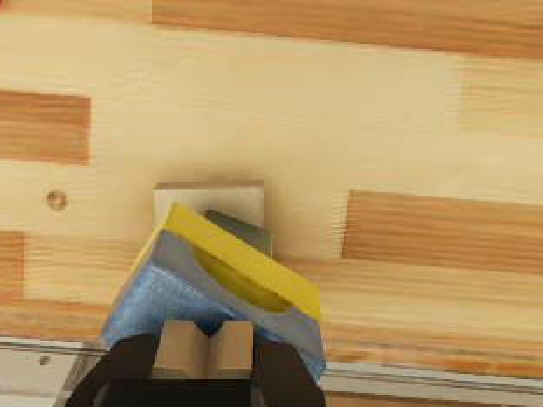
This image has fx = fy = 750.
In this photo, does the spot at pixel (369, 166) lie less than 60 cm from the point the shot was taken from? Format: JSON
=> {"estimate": true}
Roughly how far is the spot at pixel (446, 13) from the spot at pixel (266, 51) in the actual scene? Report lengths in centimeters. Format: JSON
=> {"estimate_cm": 7.2}
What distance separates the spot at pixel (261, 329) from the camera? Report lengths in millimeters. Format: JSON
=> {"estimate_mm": 216}
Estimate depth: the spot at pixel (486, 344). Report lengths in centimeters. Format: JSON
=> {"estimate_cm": 33.1}
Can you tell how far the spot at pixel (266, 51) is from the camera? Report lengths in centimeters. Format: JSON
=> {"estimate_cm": 29.1}
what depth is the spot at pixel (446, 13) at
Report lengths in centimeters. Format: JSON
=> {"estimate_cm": 28.7}
